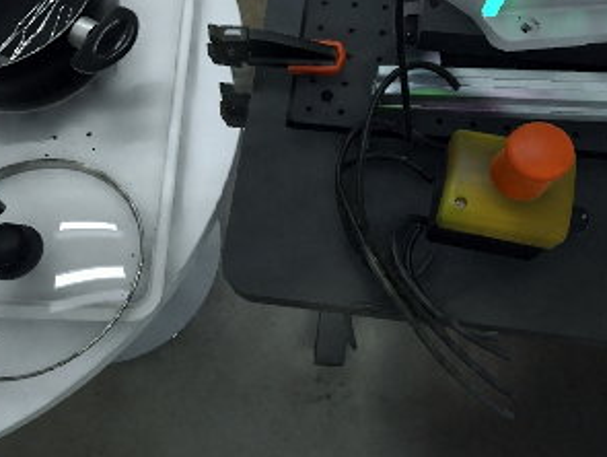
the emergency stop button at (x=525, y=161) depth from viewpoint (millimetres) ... 292
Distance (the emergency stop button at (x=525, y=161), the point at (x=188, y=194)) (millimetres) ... 380
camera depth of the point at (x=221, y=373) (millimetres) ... 1197
